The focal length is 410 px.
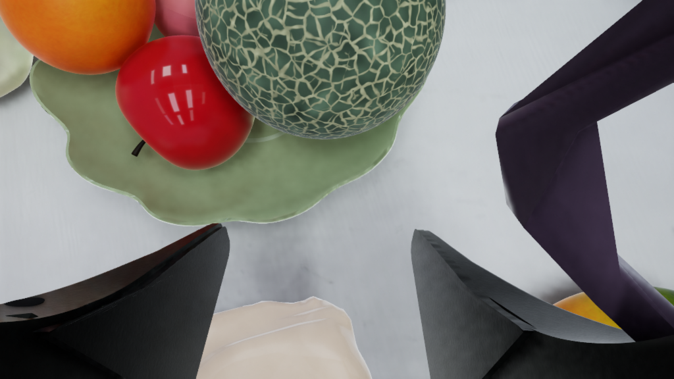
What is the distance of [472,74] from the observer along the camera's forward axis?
30.2 centimetres

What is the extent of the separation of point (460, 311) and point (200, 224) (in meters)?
0.151

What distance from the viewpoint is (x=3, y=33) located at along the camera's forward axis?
0.841ft

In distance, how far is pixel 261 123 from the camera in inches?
11.36

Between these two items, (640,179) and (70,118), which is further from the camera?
(640,179)

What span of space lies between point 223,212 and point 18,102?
195mm

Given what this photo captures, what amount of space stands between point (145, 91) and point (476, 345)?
0.192m

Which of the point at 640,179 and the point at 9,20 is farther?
the point at 640,179

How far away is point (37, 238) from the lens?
0.899 ft

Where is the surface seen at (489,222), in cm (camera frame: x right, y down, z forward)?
(10.4, 2.2, 27.8)

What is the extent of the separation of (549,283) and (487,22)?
7.74 inches

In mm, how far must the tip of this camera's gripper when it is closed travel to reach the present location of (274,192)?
113

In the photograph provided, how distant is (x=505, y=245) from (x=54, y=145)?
1.055ft

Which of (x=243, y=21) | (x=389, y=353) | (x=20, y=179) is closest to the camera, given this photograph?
(x=243, y=21)

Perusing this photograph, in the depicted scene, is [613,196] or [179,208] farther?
[613,196]

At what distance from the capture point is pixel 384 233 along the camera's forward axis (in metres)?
0.276

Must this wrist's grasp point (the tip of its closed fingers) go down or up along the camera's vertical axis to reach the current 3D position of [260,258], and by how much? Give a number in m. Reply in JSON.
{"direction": "down", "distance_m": 0.034}

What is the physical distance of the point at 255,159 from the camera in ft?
0.910

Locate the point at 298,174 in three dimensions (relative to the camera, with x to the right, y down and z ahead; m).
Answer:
(-0.025, -0.009, 0.260)

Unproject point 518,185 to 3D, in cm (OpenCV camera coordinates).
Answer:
(1.8, 0.0, 4.1)

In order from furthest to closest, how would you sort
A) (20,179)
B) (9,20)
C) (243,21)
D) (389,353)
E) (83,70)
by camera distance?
(20,179)
(389,353)
(83,70)
(9,20)
(243,21)

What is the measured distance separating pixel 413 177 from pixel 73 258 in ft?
0.773

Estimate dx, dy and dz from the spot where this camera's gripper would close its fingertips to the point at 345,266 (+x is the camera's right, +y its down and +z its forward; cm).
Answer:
(1.2, 4.0, 12.8)

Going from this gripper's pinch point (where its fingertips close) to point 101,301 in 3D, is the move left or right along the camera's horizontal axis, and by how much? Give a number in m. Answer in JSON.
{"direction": "left", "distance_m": 0.039}

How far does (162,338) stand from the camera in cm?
10.1

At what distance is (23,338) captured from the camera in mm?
60

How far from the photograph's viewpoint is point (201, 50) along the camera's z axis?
0.713 feet
